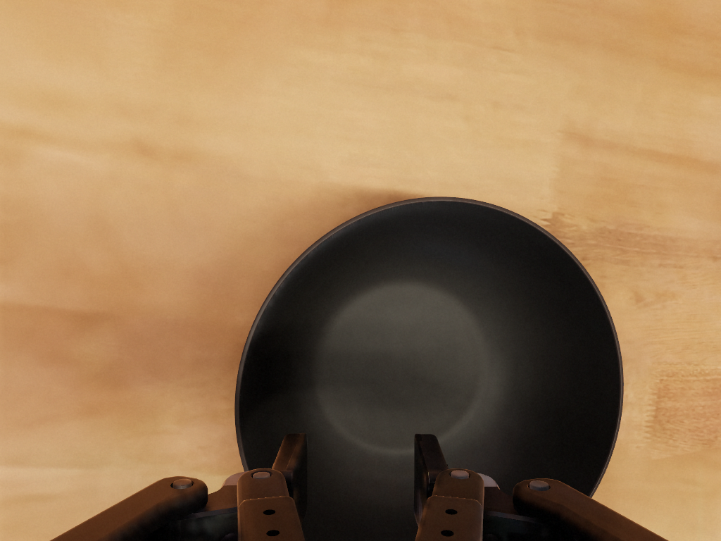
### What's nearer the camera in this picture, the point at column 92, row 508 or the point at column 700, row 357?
The point at column 92, row 508

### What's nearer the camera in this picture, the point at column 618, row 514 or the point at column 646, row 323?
The point at column 618, row 514

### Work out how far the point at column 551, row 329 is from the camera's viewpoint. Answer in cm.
30.0 cm

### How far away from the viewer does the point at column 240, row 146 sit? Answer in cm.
29.3 cm

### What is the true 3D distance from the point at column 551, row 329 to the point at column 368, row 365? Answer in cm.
9.4 cm

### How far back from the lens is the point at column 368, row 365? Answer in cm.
30.9 cm

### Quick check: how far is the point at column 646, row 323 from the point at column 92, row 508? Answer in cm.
31.0 cm

